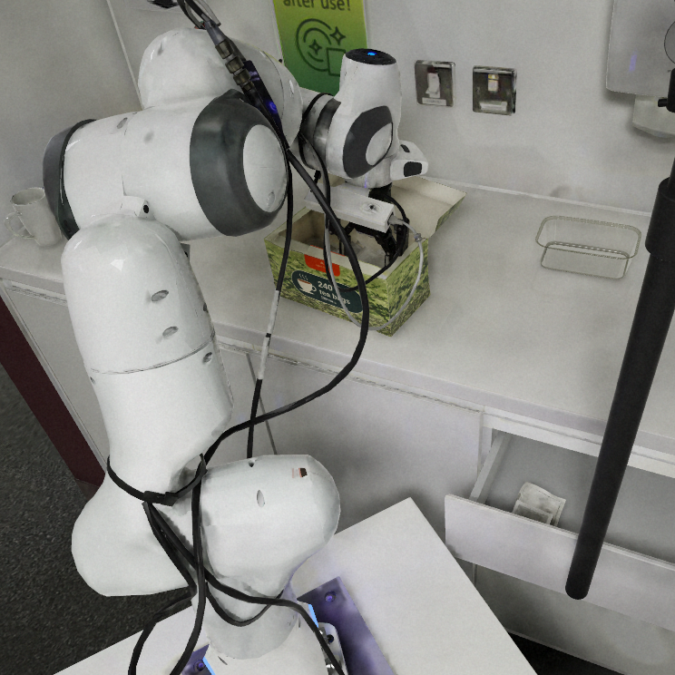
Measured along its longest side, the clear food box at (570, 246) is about 0.18 m.
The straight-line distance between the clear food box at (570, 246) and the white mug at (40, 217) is 1.05 m.
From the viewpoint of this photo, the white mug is 1.39 m away.
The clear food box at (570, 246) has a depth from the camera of 1.33 m.
